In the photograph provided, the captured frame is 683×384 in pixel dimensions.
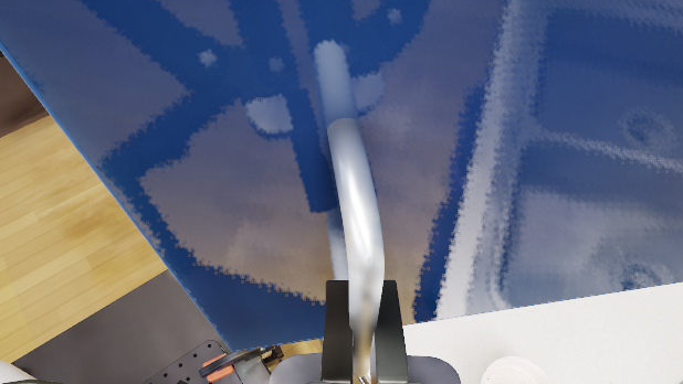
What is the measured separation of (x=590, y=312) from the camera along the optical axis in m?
0.82

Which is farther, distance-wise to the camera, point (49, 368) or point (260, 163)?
point (49, 368)

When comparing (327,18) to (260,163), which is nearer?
(327,18)

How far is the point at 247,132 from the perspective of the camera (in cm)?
10.3

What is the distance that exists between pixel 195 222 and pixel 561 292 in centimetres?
17.4

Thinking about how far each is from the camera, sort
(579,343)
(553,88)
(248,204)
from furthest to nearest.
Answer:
(579,343)
(248,204)
(553,88)

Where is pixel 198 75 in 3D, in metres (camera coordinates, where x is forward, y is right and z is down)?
(0.088, -0.024, -0.019)

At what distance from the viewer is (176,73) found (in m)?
0.09

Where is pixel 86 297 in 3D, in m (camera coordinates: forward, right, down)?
(1.726, -0.835, 0.346)

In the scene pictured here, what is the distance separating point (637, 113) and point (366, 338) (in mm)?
82

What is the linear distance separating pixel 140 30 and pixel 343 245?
91 millimetres

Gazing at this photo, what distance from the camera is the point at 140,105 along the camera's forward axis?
0.302 ft

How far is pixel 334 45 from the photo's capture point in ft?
0.28

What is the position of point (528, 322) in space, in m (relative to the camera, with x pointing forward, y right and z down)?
(0.817, 0.292, 0.204)

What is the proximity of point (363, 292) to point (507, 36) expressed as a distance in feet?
0.18

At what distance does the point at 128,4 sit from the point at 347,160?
0.04m

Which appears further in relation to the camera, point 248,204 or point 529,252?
point 529,252

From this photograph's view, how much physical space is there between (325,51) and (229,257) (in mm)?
81

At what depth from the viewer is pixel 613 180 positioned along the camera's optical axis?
145 mm

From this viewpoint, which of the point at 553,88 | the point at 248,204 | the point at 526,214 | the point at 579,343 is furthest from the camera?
the point at 579,343

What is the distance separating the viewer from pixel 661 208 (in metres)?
0.17

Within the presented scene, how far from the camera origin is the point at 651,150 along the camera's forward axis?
134mm

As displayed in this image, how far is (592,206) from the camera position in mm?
158
